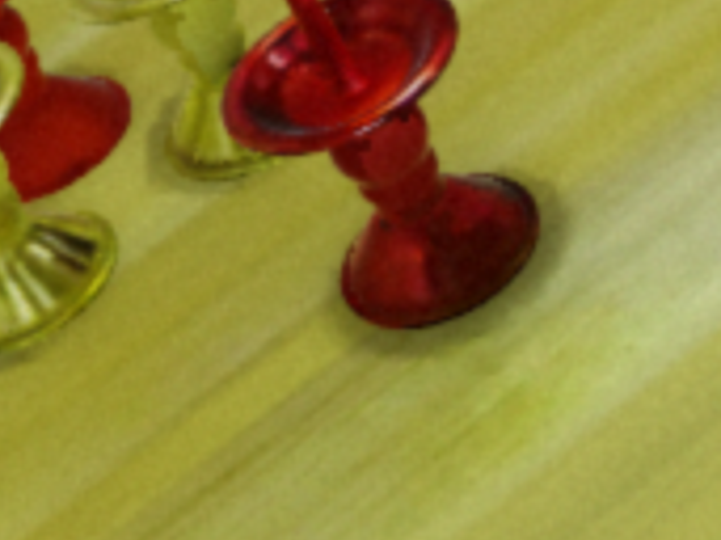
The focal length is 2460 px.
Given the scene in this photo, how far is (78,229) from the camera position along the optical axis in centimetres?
80.8

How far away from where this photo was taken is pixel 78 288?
794mm

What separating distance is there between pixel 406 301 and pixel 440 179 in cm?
3.7

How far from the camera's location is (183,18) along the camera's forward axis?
31.23 inches

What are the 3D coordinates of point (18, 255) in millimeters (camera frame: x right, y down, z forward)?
(-110, -5, 794)

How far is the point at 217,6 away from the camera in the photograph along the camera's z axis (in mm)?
795

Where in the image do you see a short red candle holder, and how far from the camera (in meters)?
(411,272), 0.718 meters

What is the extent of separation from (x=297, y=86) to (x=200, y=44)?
98 mm

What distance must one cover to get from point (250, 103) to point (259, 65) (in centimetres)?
1.6

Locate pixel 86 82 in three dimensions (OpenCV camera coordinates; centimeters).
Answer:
(-9.7, -6.6, 87.2)

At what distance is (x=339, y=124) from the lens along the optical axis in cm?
67.3

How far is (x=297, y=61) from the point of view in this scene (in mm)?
714

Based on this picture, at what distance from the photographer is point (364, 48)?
708 mm

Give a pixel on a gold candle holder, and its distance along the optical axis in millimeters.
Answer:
(61, 267), 796 millimeters

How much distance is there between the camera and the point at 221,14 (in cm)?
79.6
